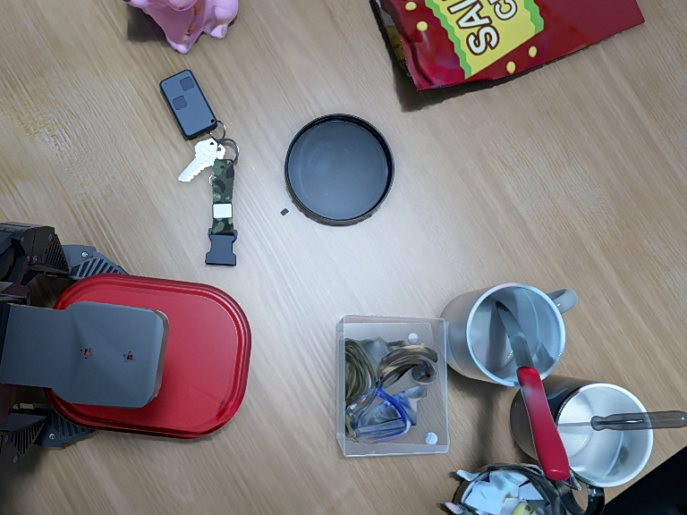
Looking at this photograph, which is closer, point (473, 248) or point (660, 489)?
point (473, 248)

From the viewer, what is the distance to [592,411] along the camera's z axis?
1.910 ft

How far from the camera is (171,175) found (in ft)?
1.89

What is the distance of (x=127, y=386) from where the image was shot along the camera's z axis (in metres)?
0.30

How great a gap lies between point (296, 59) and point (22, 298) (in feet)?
1.23

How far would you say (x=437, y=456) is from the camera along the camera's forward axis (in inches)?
22.53

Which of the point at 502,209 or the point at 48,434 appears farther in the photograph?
the point at 502,209

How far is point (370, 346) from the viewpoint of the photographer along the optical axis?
1.857 feet

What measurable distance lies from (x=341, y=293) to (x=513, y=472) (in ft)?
0.69

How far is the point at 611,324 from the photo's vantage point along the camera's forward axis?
60.3 centimetres

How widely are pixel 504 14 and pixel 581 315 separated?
0.924 feet

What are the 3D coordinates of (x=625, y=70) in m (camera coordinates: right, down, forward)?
(0.271, -0.181, 0.633)

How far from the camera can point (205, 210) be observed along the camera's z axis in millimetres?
575

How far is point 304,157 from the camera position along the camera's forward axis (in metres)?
0.59

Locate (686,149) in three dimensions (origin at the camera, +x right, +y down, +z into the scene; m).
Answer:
(0.326, -0.103, 0.630)

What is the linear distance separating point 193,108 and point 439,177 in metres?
0.23

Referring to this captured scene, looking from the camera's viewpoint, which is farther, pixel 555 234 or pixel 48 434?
pixel 555 234
